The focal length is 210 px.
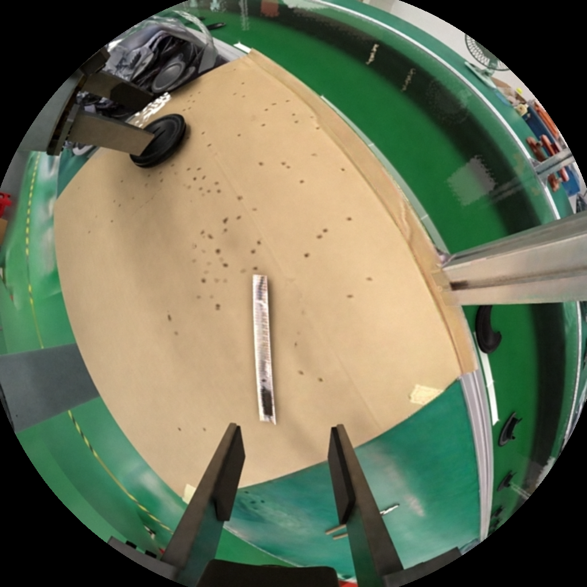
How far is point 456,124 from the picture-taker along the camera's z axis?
9.56 inches

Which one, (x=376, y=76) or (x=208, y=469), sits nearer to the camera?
(x=208, y=469)

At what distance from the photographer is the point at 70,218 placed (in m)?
0.187

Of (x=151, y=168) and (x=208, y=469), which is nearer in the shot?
(x=208, y=469)

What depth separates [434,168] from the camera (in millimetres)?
228

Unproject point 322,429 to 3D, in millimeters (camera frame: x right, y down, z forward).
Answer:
(29, 135, 183)

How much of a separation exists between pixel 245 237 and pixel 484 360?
0.358m

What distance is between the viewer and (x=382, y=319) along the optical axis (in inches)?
7.31

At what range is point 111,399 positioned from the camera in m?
0.178

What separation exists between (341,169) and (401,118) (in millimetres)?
203

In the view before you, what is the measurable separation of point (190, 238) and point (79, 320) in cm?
20.2

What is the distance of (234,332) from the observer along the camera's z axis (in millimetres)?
189

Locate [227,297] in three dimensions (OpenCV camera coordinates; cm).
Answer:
(-6.0, 0.3, 19.0)

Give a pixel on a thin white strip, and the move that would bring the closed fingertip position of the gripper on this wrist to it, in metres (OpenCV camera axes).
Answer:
[262, 337], offset (-0.022, -0.052, 0.073)

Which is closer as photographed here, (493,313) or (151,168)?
(151,168)

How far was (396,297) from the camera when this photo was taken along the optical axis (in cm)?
18.5

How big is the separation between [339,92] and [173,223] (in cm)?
31.9

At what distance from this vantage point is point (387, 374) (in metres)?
0.184
